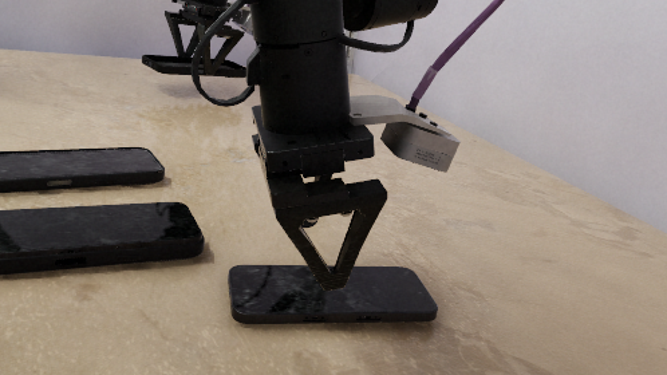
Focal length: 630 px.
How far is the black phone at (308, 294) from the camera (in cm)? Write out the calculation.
True size: about 14.7 cm
Endpoints: (229, 294), (429, 294)
Size in the image = 429 - 229 = 200 px
Distance from the camera = focal length * true size / size in the image = 630 * 14.7 / 200 = 46.3 cm
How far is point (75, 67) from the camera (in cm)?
100.6
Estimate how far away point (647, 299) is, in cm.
55.9
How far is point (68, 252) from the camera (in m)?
0.441
